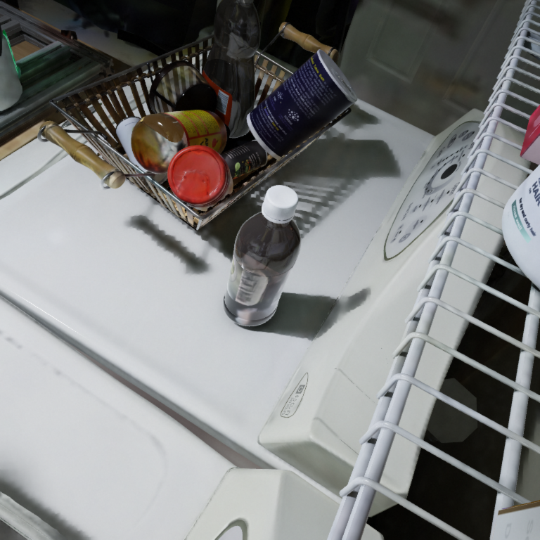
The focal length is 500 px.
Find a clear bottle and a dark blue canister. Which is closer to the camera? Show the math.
Clear bottle: pixel (251, 293), depth ~ 52.2 cm
Dark blue canister: pixel (305, 88), depth ~ 66.0 cm
Depths: 52.2 < 66.0
Closer: clear bottle
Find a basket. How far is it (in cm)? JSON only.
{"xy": [83, 154], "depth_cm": 49.7}
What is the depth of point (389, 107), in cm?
215.0
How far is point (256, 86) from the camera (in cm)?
78.2
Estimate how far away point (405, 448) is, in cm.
45.1
